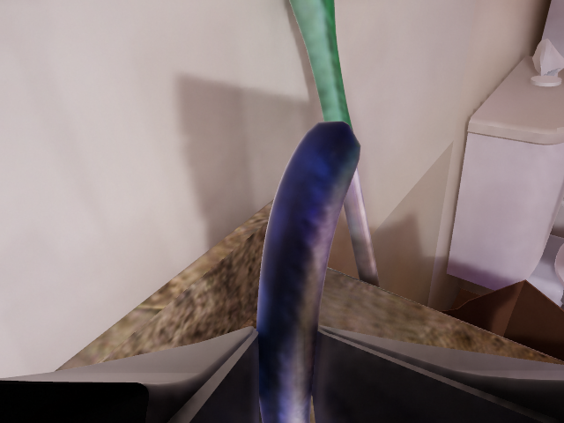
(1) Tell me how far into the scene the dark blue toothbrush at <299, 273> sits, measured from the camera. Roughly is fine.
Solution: 6 cm
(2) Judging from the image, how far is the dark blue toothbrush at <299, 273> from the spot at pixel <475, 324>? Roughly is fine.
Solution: 111 cm
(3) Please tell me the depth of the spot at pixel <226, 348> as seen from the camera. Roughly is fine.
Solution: 4 cm
